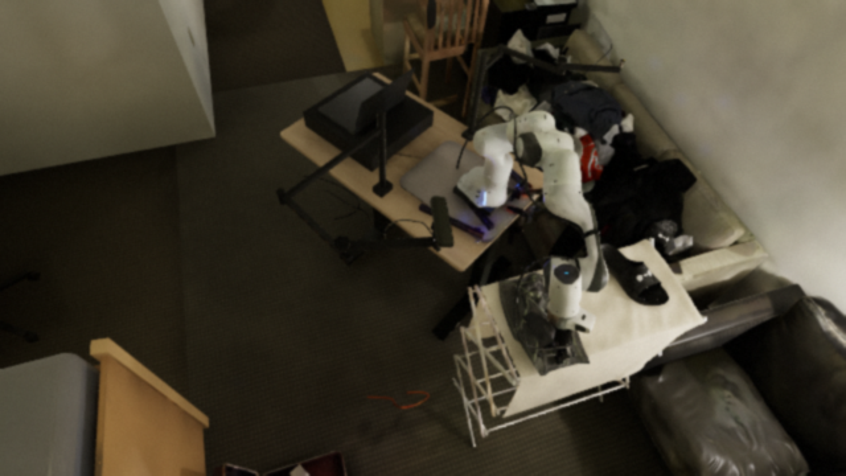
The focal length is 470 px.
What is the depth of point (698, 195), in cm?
232.8
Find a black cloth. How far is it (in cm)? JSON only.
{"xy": [620, 204], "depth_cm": 245.3}
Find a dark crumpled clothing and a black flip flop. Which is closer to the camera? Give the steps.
Dark crumpled clothing: pixel (587, 115), depth ≈ 262.4 cm
Black flip flop: pixel (654, 292), depth ≈ 166.8 cm
Comparison: 166.8 < 262.4
Answer: black flip flop
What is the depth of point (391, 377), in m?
2.507
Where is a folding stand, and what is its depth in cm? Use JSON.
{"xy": [505, 373], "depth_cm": 153.4}
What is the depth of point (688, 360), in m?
2.215
